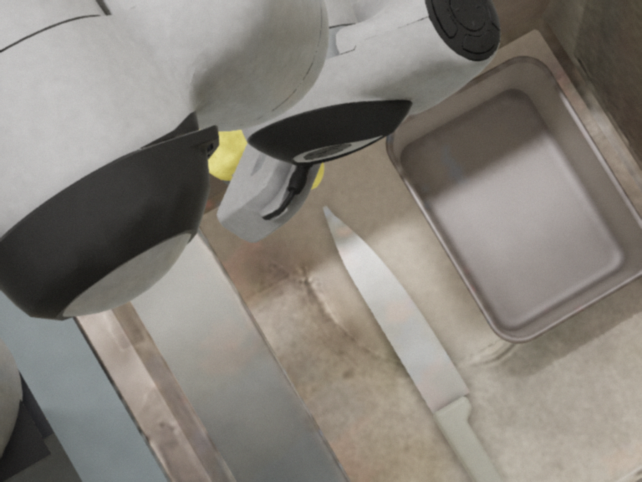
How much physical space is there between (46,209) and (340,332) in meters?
1.017

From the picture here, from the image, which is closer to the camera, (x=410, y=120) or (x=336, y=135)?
(x=336, y=135)

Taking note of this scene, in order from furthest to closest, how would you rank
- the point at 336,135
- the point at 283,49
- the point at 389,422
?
the point at 389,422 > the point at 336,135 > the point at 283,49

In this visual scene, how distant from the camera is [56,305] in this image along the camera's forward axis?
793 millimetres

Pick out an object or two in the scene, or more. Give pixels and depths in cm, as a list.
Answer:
- gray tray (506,238): 180.3 cm
- knife (436,366): 176.2 cm

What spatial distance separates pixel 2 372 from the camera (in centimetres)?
139.1

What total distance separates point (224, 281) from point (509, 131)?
1.519 ft

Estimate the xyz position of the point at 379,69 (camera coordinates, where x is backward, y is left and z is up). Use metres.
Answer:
(-1.163, -0.037, 0.108)

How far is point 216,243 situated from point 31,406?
38.4 centimetres

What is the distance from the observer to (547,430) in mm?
1769

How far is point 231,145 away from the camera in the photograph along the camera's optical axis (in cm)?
138.7

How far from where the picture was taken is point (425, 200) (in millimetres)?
1802

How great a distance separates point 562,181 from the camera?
181.9 centimetres

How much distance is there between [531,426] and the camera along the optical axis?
1768 mm

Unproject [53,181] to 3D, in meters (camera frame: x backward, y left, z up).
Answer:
(-0.772, 0.112, 0.025)

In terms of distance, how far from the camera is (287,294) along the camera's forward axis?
1.776 m

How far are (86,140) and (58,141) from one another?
12 mm

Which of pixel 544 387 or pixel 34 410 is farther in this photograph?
pixel 544 387
